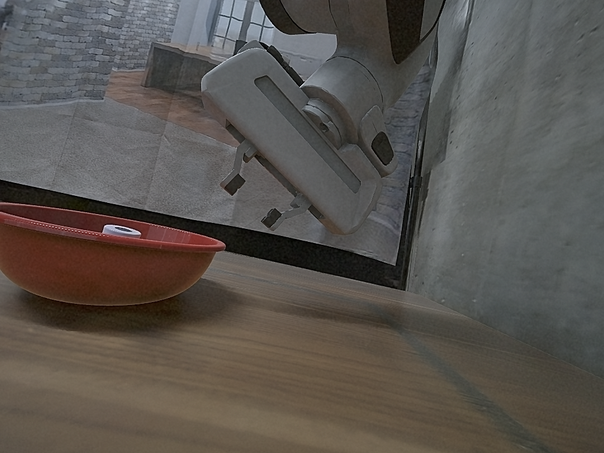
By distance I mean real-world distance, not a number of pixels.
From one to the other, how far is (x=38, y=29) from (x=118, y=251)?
35.61 inches

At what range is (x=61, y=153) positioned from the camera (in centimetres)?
55.2

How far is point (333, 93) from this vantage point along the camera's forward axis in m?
0.197

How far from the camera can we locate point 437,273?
1.874ft

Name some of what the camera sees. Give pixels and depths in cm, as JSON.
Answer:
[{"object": "red bowl", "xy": [110, 272], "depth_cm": 13.5}]

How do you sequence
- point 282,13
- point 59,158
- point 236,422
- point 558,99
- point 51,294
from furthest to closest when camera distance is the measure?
point 59,158
point 558,99
point 282,13
point 51,294
point 236,422

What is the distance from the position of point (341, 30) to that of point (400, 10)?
56mm

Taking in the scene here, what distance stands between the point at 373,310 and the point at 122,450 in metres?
0.302

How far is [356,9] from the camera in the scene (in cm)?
17.9

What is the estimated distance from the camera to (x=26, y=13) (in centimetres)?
58.1

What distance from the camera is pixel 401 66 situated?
223mm

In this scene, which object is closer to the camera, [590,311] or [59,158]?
[590,311]

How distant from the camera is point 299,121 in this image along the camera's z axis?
214 millimetres

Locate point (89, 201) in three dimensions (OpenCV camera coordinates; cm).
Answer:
(-60.2, -7.1, 62.5)

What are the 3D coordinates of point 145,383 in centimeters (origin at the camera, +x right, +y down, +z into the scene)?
(-7.0, 7.0, 9.9)

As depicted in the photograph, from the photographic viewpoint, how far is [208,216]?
1.840 feet

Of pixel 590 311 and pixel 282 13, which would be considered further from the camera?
pixel 590 311

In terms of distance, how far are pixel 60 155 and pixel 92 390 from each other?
0.736 m
